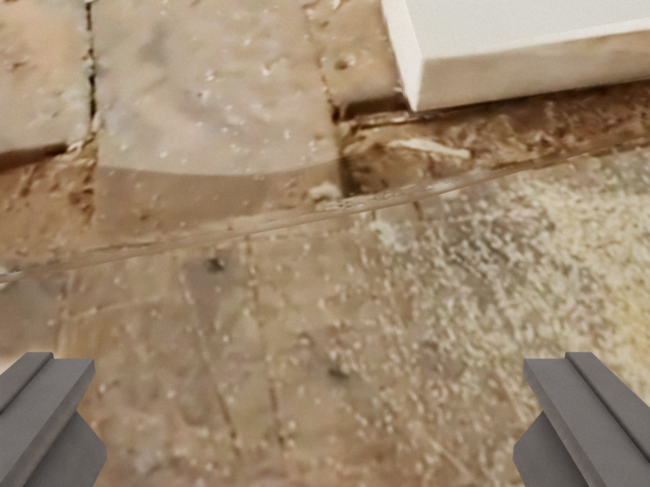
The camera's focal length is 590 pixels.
1. What left-right and up-down translation of the end effector aligns it with point [591, 2], leaving depth alone?
5.8 in to the right, 3.4 in up.
2. Aligning with point [494, 101]. Lateral correction? Vertical correction?
4.1 in to the right, 1.3 in up.
3. Distance the end effector must still advance to draw even with point [591, 2]?
9.5 in.
4. Point [575, 43] is the target. How far do I shift sideways and vertically to align?
5.5 in to the right, 2.6 in up.
